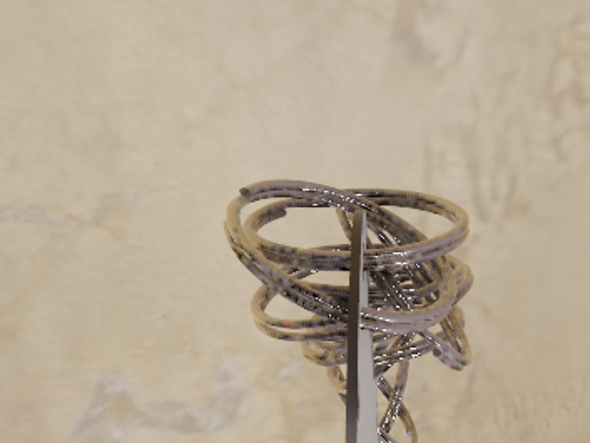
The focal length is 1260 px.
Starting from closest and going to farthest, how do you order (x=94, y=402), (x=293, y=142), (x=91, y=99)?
(x=91, y=99)
(x=293, y=142)
(x=94, y=402)

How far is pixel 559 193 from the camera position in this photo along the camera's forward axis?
16.56 inches

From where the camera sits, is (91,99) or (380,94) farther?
(380,94)

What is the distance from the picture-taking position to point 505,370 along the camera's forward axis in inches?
18.06

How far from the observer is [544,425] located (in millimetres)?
483

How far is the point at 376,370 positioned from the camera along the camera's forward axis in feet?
0.56

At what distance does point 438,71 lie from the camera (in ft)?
1.24

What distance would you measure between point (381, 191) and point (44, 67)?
218 mm

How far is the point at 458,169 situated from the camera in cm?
40.1

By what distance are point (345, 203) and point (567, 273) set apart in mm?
328

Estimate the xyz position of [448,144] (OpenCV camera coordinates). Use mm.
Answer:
(49, -24, 395)

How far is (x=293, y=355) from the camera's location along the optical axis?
42.1 centimetres

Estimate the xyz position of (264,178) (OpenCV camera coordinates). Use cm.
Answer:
(-0.9, -1.3, 37.9)

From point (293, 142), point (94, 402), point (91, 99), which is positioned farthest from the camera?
point (94, 402)

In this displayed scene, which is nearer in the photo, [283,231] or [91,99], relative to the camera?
[91,99]

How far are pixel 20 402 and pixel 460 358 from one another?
0.28m

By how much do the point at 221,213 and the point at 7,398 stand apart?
0.09 m

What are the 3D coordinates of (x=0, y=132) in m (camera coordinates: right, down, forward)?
(-0.078, -0.024, 0.345)

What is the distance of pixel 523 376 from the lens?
1.522ft

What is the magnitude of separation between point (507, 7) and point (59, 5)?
13.2 cm

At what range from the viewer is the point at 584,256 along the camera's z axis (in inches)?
17.35

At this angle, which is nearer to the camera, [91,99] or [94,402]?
[91,99]

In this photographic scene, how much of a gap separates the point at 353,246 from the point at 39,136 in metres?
0.25
